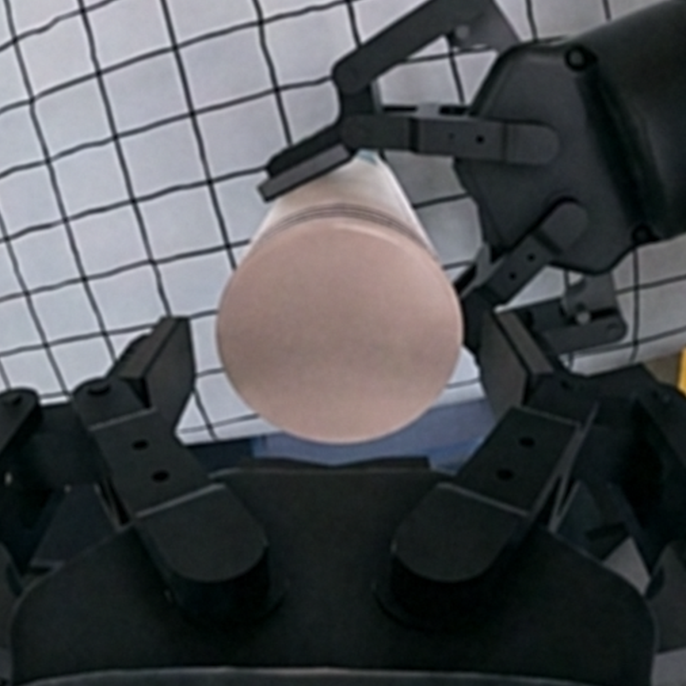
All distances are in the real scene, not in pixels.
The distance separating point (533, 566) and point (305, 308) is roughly 86 mm.
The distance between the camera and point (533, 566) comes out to 67 mm.
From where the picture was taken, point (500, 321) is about 137 mm away.
